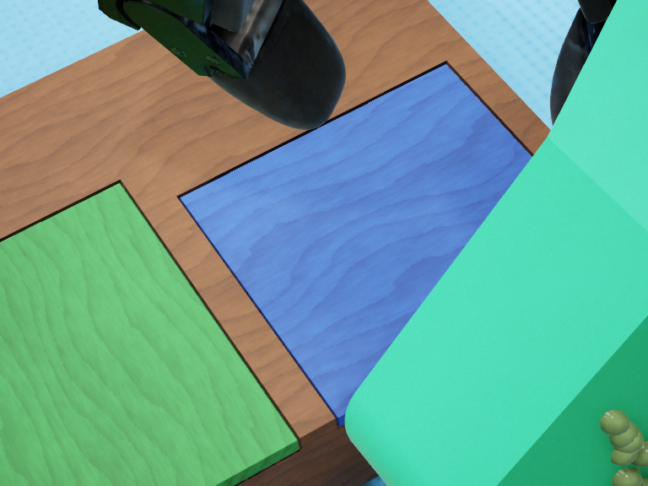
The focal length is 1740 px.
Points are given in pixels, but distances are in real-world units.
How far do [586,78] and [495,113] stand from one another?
0.215m

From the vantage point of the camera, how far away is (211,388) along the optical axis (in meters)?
0.386

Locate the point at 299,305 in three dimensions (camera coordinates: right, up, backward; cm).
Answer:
(-0.6, -1.4, -39.8)

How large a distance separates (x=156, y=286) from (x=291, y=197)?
4.0 centimetres

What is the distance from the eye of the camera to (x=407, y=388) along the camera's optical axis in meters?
0.214

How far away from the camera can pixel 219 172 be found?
42.6 cm

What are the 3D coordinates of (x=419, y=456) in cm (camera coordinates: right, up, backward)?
(1.1, -2.5, -20.7)

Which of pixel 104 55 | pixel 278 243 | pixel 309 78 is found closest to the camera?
pixel 309 78

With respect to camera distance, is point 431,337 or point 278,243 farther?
point 278,243

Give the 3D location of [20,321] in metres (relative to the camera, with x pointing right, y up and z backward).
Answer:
(-0.071, -0.018, -0.404)

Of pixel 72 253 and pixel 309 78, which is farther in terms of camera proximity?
pixel 72 253

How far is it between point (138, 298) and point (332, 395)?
5.4 cm

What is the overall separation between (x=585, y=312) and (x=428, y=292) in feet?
0.658

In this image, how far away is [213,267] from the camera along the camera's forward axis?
0.407 m

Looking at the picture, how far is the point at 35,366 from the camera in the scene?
1.297 ft

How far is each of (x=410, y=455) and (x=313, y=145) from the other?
0.226 meters

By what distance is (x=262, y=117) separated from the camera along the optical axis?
0.436 meters

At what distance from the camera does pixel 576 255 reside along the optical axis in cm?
20.1

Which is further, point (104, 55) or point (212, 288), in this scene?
point (104, 55)

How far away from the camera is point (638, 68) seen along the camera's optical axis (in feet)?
0.681

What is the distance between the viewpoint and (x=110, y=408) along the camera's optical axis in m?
0.386

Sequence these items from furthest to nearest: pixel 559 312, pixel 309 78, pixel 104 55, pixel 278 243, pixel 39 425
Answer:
pixel 104 55 → pixel 278 243 → pixel 39 425 → pixel 309 78 → pixel 559 312
